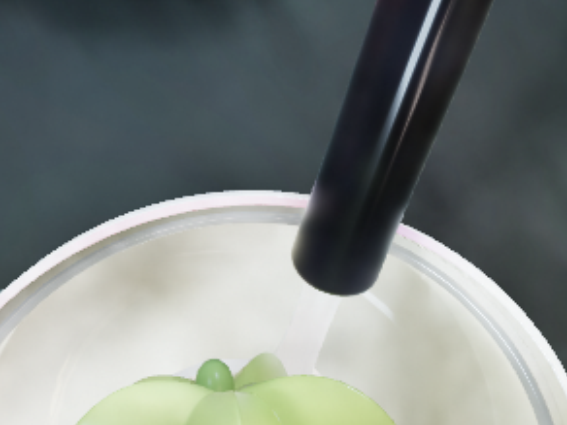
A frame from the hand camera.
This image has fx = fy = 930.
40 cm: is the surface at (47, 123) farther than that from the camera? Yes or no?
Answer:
No.
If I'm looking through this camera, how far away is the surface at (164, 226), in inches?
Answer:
5.8
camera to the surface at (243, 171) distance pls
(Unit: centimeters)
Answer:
20.0
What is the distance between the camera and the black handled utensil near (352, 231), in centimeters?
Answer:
12.7
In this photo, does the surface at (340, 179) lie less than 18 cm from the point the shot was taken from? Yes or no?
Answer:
Yes.
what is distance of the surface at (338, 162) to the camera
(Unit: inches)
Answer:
4.9
